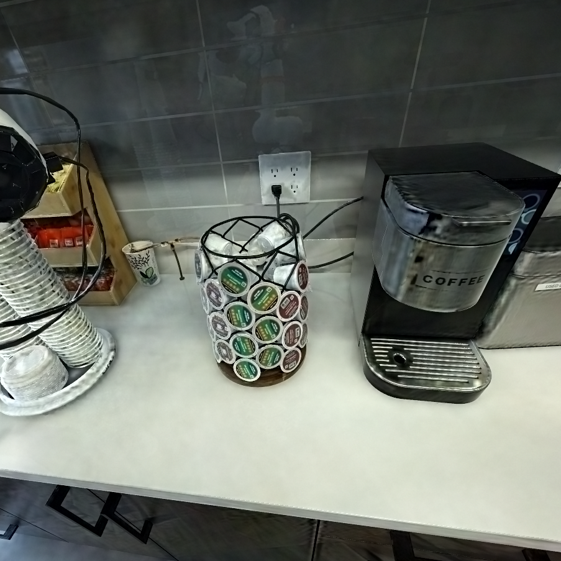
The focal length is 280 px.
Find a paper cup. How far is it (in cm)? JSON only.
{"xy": [144, 263], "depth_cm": 80.0}
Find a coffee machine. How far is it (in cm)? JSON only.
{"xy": [488, 202], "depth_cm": 31.0}
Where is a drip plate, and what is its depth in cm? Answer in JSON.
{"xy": [440, 367], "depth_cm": 48.4}
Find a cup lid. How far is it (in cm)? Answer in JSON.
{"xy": [36, 365], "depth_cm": 51.6}
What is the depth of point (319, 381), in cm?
53.5
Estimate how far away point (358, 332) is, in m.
0.591
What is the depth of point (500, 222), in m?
0.276
